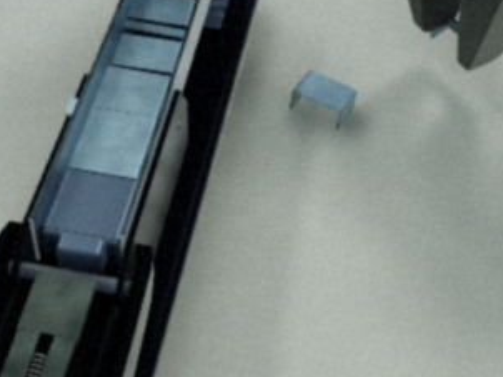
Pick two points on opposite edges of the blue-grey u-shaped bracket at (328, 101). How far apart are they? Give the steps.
Physical span ≈ 1.4 cm
Edge pixels: (296, 86), (350, 111)
Span in pixels = √((350 − 296)² + (111 − 86)²) = 60 px
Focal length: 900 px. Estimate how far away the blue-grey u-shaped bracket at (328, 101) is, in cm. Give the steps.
Distance from the camera = focal length × physical span / span in pixels = 900 × 1.4 / 60 = 21.0 cm
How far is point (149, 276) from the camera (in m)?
0.145
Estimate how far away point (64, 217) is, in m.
0.151
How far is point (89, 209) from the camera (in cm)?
15.3
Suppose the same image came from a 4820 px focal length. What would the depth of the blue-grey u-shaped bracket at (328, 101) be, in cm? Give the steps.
Distance from the camera = focal length × physical span / span in pixels = 4820 × 1.4 / 60 = 112.5 cm
